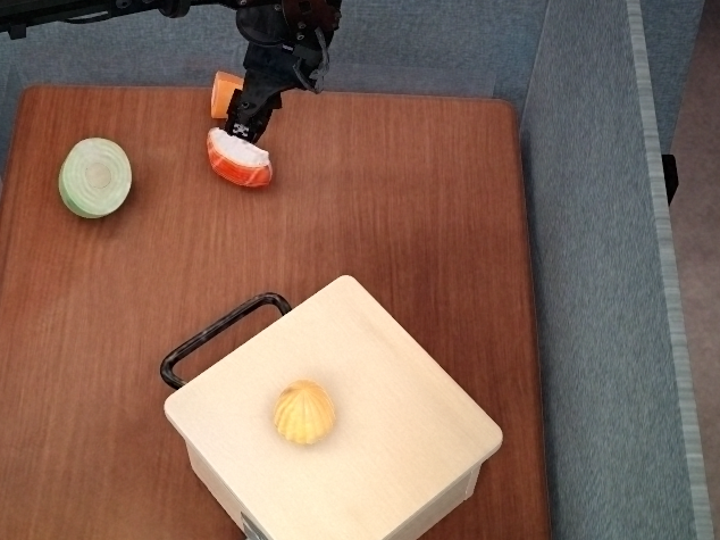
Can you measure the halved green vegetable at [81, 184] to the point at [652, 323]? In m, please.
0.462 m
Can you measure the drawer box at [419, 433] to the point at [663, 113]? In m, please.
0.500 m
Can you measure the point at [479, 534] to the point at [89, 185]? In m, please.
0.372 m
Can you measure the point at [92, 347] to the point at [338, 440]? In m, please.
0.229 m
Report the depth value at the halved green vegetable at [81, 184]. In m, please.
0.906 m
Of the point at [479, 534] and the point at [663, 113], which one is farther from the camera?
The point at [663, 113]
